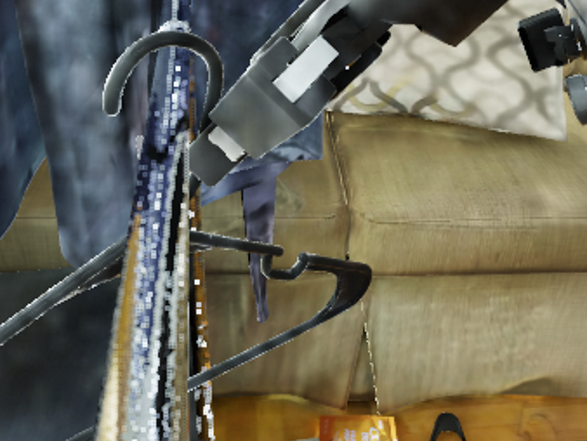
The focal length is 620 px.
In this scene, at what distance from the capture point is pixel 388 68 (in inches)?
51.12

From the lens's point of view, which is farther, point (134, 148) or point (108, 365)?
point (134, 148)

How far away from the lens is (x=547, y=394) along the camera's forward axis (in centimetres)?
127.2

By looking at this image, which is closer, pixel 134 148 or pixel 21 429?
pixel 21 429

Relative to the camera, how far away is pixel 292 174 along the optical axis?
1116 mm

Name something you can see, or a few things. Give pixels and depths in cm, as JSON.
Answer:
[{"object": "metal clothes rack", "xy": [131, 438], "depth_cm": 11.6}]

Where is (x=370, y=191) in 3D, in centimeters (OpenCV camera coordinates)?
(13.4, -5.2, 106.8)

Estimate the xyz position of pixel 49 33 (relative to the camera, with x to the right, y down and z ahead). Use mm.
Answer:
(-265, -204, 664)

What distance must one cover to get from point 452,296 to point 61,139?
72.0 centimetres

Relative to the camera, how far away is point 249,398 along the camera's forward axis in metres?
1.279

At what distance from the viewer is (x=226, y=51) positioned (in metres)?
0.713

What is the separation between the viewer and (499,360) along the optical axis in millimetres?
1224

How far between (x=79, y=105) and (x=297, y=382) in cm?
73.4

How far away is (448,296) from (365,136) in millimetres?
358

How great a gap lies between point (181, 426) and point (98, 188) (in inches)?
27.43

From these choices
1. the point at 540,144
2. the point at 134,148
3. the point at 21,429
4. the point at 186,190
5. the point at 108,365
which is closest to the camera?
the point at 108,365

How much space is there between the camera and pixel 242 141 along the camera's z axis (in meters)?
0.243

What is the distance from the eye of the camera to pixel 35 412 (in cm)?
66.7
